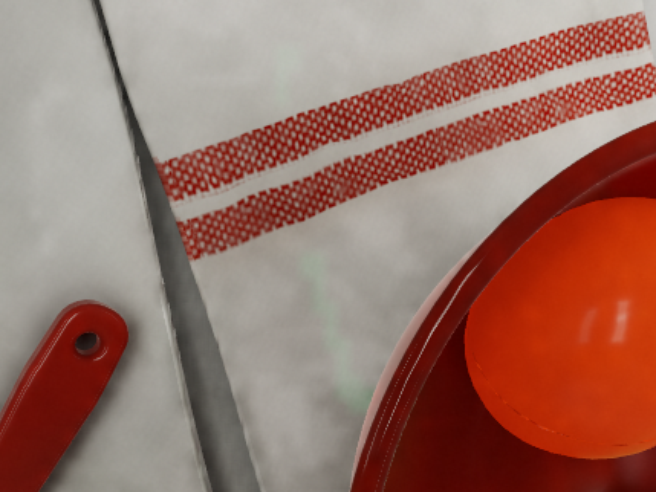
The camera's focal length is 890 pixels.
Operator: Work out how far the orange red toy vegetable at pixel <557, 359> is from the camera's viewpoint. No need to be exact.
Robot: 15cm.
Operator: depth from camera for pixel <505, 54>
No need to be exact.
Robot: 23cm.
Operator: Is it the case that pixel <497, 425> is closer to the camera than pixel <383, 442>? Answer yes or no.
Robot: No.
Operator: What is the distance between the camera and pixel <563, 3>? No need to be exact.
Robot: 23cm.
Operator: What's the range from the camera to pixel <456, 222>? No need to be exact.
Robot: 23cm.
